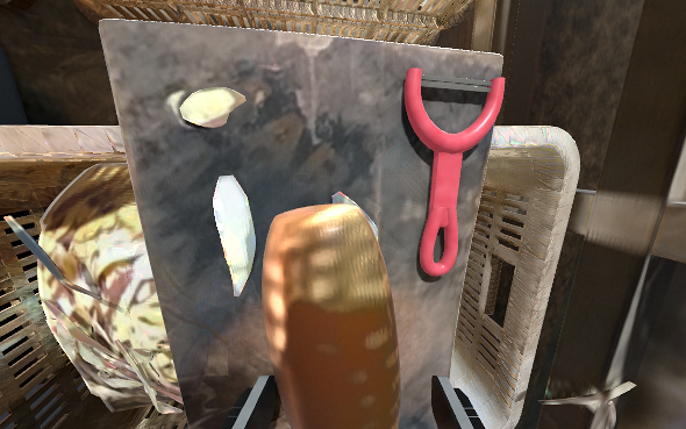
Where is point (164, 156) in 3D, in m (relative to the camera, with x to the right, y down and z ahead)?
(-0.094, -0.031, 0.124)

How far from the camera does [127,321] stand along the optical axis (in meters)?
0.21

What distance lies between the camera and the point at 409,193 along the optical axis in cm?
15.1

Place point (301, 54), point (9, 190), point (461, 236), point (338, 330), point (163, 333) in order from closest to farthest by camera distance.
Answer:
1. point (338, 330)
2. point (301, 54)
3. point (461, 236)
4. point (163, 333)
5. point (9, 190)

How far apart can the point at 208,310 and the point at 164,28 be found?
0.16m

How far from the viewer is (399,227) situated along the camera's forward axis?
0.15 m

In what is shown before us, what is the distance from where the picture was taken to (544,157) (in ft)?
0.61

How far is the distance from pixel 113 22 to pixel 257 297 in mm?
158

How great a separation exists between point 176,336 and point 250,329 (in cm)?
4.4

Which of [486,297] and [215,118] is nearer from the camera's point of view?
[215,118]

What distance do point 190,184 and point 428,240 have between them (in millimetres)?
151

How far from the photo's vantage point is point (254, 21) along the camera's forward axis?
1.049 feet

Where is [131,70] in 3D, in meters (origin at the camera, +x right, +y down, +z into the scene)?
(-0.101, -0.070, 0.113)

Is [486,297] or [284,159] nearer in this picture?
[284,159]

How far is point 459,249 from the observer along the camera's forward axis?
0.551 feet

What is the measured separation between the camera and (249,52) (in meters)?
0.12

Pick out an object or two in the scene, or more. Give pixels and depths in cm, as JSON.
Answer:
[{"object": "red handheld peeler", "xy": [443, 178], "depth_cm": 14.3}, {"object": "loose peel", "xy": [228, 187], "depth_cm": 13.1}, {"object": "sweet potato", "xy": [331, 369], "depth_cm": 9.8}]

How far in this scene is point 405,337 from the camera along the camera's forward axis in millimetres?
180
